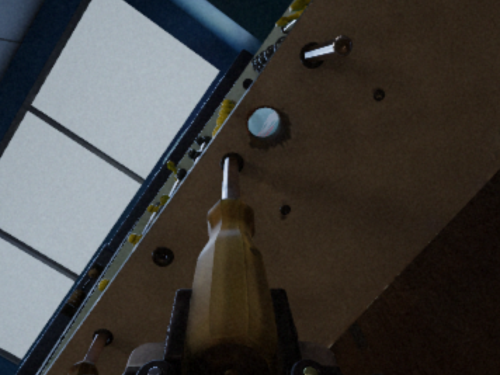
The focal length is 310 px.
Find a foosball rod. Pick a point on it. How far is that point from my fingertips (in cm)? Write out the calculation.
Where the fingertips would meet: pixel (231, 305), depth ≈ 14.4 cm
Foosball rod: pixel (233, 372), depth ≈ 10.7 cm
Ahead = object depth - fingertip depth = 10.7 - 14.4 = -3.7 cm
Right of the fingertips ≈ 0.0 cm
Down from the fingertips ≈ 0.5 cm
Total distance = sqrt(ahead^2 + right^2 + down^2) = sqrt((-3.7)^2 + 0.0^2 + 0.5^2) = 3.7 cm
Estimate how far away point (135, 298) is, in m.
0.41
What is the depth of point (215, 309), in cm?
11.5
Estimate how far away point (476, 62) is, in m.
0.34
